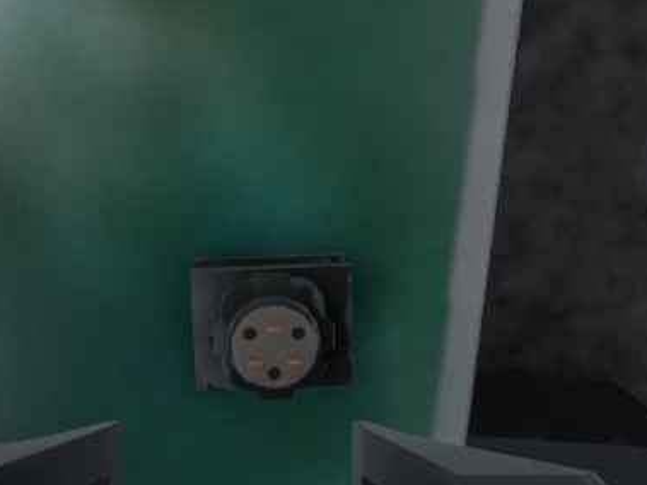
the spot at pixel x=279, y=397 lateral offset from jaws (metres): 0.01 to the right
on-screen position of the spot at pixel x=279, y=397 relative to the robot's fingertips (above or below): above
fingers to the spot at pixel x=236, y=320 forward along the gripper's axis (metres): 0.05
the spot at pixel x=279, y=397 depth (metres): 0.21
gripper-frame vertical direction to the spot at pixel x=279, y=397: down
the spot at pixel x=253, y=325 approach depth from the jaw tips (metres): 0.05
